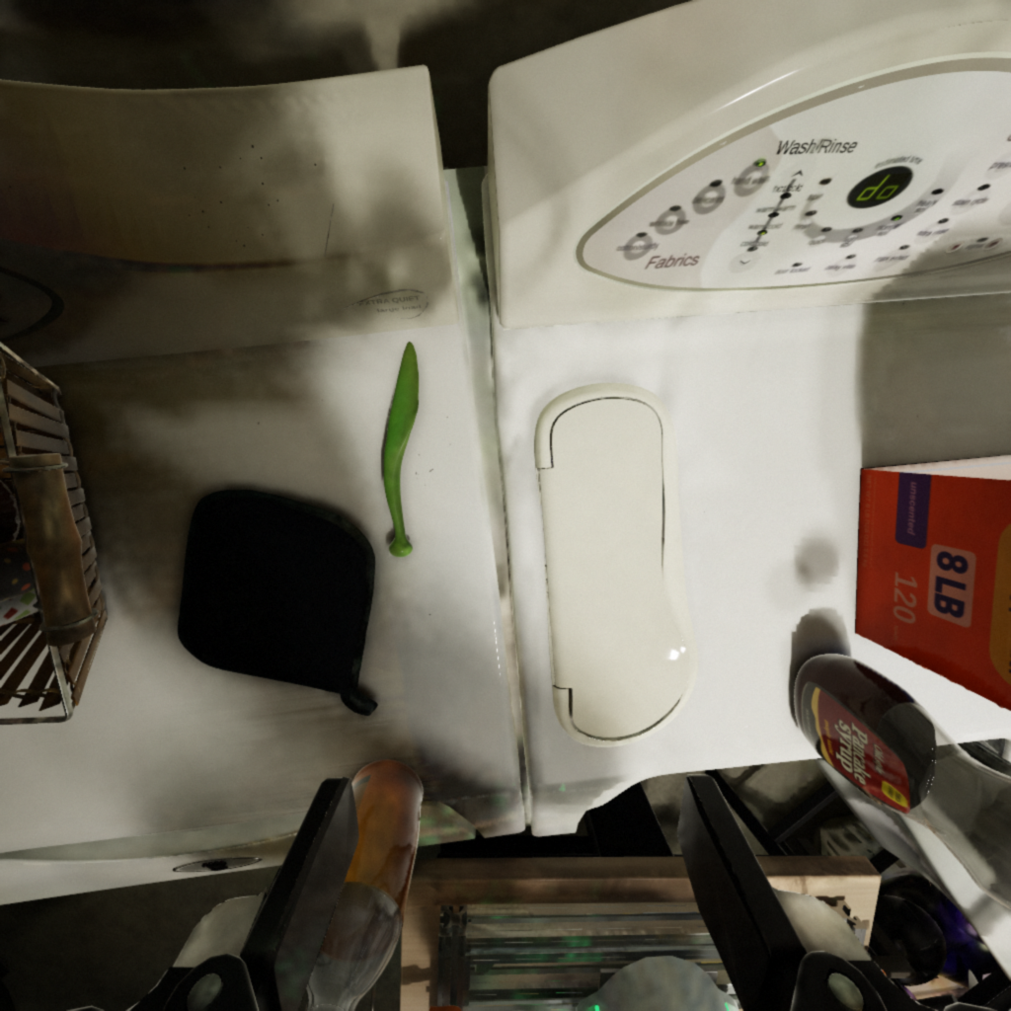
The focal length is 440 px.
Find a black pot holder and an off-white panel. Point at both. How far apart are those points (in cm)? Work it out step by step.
Black pot holder: at (263, 571), depth ≈ 36.7 cm
Off-white panel: at (599, 639), depth ≈ 39.1 cm
Offset in the image plane ≈ 29.0 cm
Depth offset = 39.1 − 36.7 = 2.4 cm
Total distance = √(offset in the image plane² + depth offset²) = √(29.0² + 2.4²) = 29.1 cm
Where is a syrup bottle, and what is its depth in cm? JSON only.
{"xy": [889, 734], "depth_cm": 32.6}
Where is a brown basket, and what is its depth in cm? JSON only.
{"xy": [50, 462], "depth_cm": 23.3}
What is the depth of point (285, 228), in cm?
28.2
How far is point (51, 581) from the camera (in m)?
0.235
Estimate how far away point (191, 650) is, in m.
0.388
